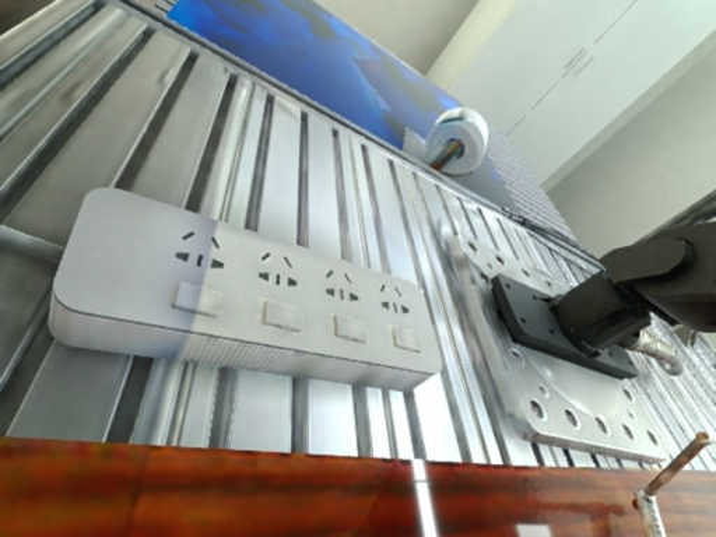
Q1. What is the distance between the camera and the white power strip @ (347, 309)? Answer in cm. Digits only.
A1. 23.2

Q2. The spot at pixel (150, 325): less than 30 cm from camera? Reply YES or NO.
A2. YES.

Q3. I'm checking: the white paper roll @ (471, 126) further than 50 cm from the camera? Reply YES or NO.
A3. YES.

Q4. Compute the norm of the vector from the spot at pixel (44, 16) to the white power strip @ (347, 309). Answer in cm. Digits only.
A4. 31.6

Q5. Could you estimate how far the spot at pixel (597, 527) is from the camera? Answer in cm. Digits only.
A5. 28.0

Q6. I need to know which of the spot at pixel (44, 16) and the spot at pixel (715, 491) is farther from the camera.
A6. spot at pixel (715, 491)

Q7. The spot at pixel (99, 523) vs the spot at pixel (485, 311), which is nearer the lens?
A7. spot at pixel (99, 523)

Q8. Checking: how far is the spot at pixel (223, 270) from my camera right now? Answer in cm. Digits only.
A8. 19.8

